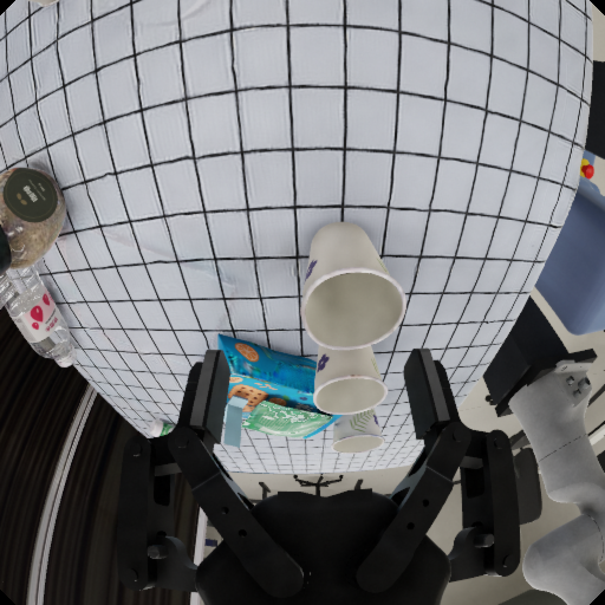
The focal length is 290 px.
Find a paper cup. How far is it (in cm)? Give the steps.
Position in the image: (333, 313)
Endpoints: (310, 244), (376, 342)
Apparent size = sqrt((376 - 310)**2 + (342 - 244)**2) = 118 px
Real size ~ 9.1 cm
Depth = focal length * real size / apparent size = 290 * 9.1 / 118 = 22.4 cm
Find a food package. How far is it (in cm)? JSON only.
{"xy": [297, 424], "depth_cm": 34.8}
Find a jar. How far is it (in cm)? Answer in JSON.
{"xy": [36, 228], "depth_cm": 15.8}
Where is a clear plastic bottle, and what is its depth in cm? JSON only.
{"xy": [18, 290], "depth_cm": 20.8}
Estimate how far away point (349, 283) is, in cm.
25.1
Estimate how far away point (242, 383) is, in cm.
30.6
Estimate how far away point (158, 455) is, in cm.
8.8
